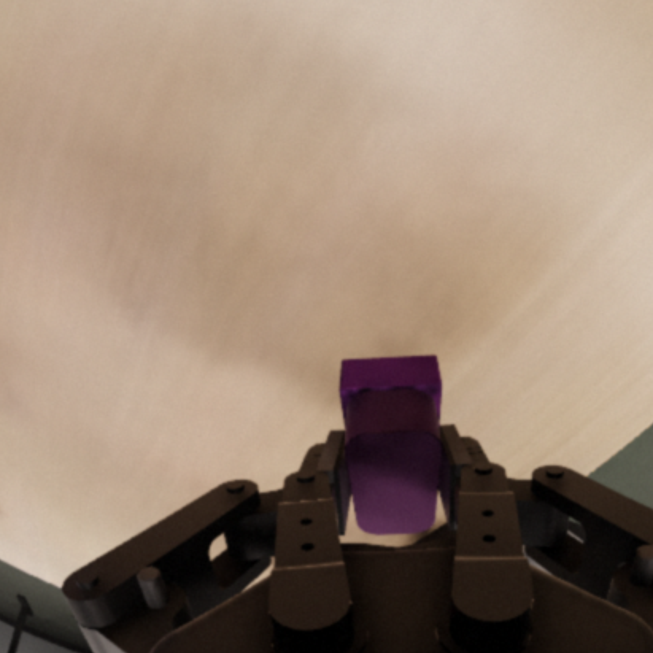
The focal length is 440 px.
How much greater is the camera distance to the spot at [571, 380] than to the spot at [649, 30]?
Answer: Roughly 0.097 m
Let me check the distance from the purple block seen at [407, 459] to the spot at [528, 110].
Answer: Roughly 0.128 m
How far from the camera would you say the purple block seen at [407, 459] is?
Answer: Roughly 0.124 m
